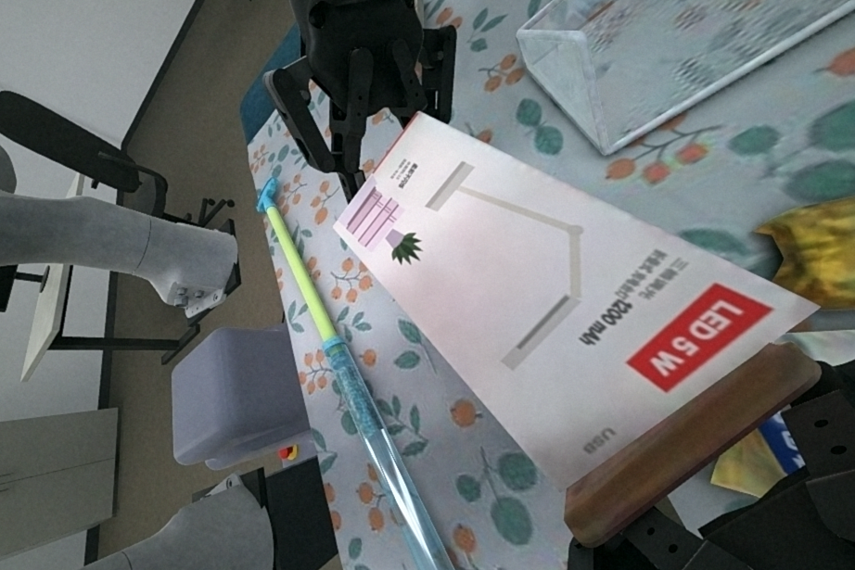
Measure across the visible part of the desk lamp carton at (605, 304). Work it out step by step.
Physical size ~ 16.0 cm
Edge pixels: (476, 139), (722, 454)
Size in pixels = sqrt((722 - 476)**2 + (454 - 139)**2) = 400 px
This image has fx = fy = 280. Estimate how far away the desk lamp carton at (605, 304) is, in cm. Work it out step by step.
Distance = focal length * physical size / size in pixels = 280 * 16.0 / 400 = 11.2 cm
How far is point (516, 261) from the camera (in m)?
0.133
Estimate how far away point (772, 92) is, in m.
0.199
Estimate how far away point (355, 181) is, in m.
0.209
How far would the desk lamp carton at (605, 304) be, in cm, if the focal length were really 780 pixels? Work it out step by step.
Distance = focal length * physical size / size in pixels = 780 * 16.0 / 400 = 31.2 cm
